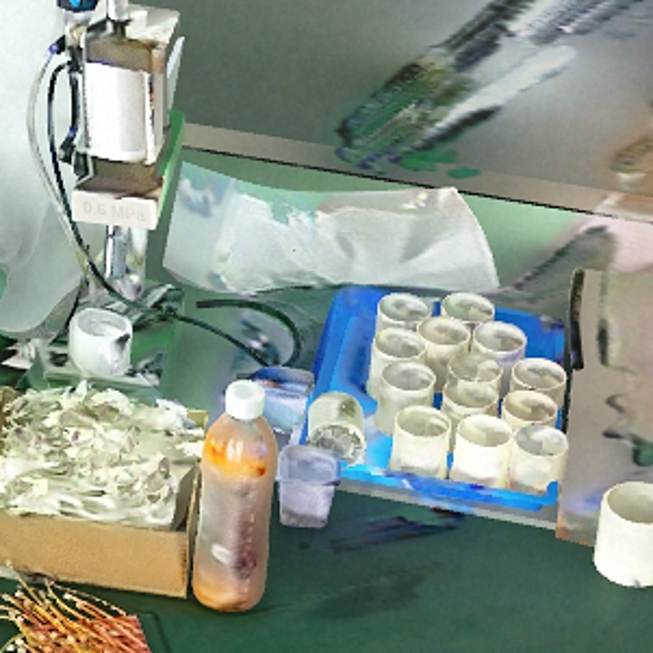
Width of the plastic bottle seen at (235, 445) please.
Answer: Best guess: 0.2 ft.
I want to know how far the plastic bottle seen at (235, 445) is from the camera.
Answer: Looks like 11.1 ft.
